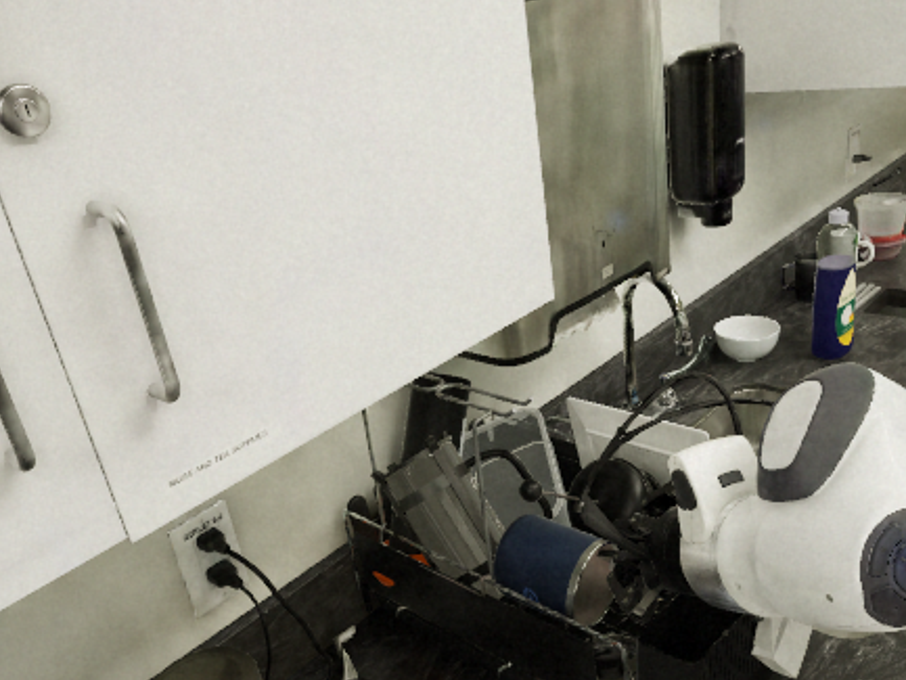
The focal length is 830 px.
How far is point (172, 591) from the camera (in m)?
0.878
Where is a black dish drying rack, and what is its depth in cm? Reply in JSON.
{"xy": [530, 643], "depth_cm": 81.9}
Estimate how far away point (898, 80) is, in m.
1.292
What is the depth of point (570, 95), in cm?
86.1
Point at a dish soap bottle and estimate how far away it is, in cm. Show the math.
Position in the image: (835, 266)
Endpoints: (832, 359), (836, 224)
Size in the image = sqrt((836 - 832)**2 + (359 - 224)**2) = 135 px
Real size ~ 24.1 cm
Distance from the camera = focal length * real size / size in the image = 830 * 24.1 / 135 = 148.2 cm
